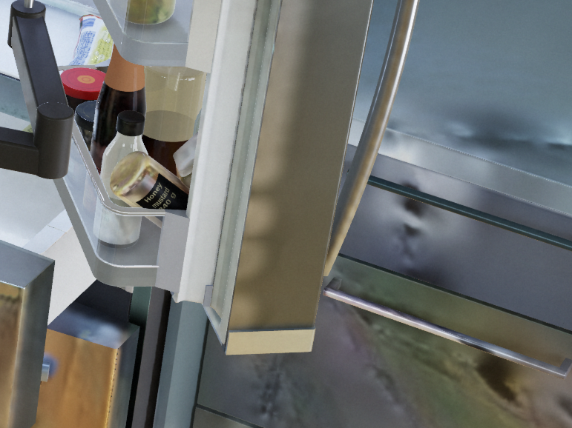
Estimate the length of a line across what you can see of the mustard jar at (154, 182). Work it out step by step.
Real size: about 5.4 cm
Opposite edges: (136, 207), (165, 168)
Size in pixels = sqrt((165 - 136)^2 + (207 - 168)^2) = 49 px
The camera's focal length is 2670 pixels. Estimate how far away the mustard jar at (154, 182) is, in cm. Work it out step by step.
Distance = focal length * real size / size in pixels = 2670 * 5.4 / 49 = 294.2 cm
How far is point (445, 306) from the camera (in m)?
3.455
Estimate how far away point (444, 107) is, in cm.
342.9
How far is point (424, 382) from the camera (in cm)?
351.9
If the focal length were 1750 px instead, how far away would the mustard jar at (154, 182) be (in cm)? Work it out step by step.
Distance = focal length * real size / size in pixels = 1750 * 5.4 / 49 = 192.9 cm
